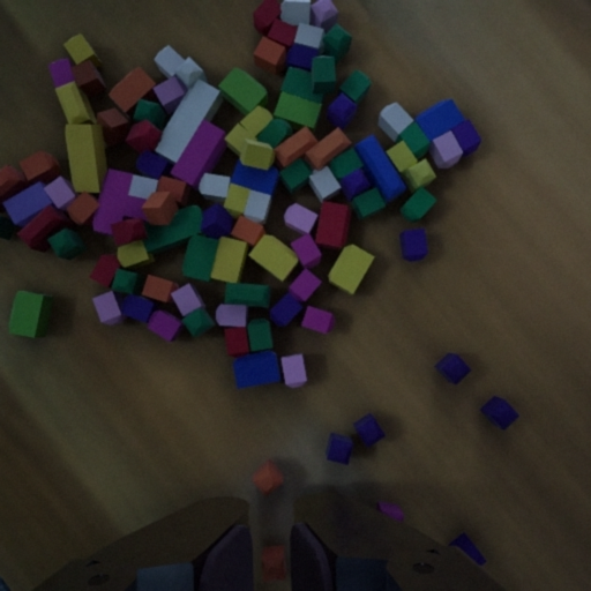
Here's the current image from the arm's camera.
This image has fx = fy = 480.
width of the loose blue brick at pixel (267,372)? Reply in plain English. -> 0.012 meters wide.
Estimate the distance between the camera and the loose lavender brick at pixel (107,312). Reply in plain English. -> I'd say 0.180 meters.
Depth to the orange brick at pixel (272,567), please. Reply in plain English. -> It's 0.172 meters away.
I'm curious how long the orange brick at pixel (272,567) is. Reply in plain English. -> Somewhere around 0.012 meters.
